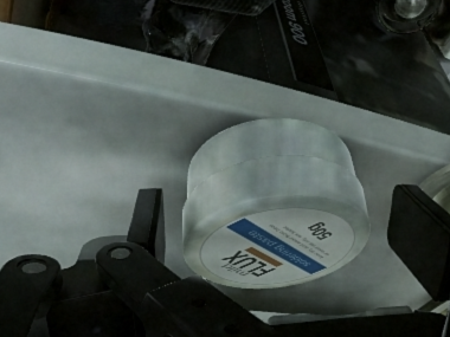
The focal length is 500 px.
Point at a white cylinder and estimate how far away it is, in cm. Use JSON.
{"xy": [297, 173], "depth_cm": 13.9}
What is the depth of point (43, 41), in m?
0.136
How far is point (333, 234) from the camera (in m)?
0.154
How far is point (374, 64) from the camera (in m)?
0.400
